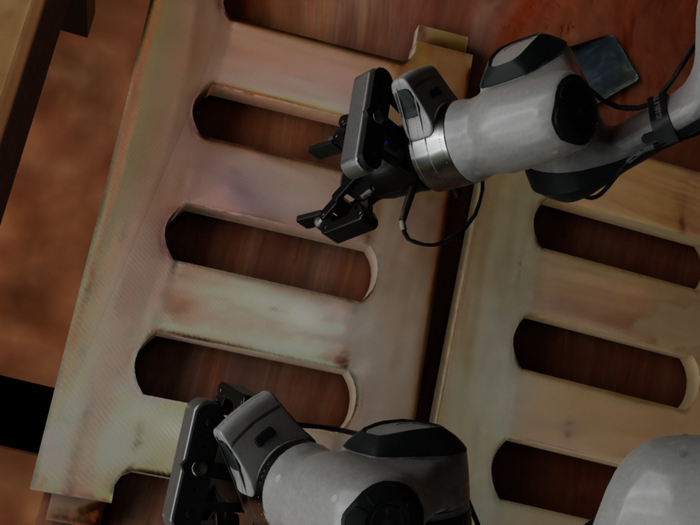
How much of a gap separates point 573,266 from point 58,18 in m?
0.719

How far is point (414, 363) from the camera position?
49.47 inches

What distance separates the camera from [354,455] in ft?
3.082

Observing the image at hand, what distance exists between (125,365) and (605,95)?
2.314 ft

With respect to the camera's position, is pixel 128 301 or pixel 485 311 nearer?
pixel 128 301

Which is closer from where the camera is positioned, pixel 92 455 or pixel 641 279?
pixel 92 455

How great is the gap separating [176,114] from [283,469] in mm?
484

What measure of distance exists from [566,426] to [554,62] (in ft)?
1.433

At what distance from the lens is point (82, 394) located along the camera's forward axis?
3.832 feet

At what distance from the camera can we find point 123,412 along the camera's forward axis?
1172 millimetres

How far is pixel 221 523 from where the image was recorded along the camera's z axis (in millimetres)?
1080

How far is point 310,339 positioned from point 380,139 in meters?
0.259

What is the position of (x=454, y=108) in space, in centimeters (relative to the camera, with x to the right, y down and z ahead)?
(10.5, -15.5, 110.4)

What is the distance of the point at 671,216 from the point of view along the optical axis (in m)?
1.375

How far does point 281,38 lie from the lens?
1.311 metres

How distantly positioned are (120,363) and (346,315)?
25.9 centimetres

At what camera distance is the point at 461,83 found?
1.350 metres

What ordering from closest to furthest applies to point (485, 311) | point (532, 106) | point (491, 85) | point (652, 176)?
point (532, 106)
point (491, 85)
point (485, 311)
point (652, 176)

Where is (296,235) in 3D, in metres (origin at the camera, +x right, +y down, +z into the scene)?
(-0.063, -0.031, 1.294)

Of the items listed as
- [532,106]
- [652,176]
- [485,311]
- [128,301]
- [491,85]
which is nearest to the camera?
[532,106]

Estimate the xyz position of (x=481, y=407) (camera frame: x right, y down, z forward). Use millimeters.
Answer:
(152, 168, 1265)

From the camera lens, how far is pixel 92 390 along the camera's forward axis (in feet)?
3.841

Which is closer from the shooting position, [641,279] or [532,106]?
[532,106]
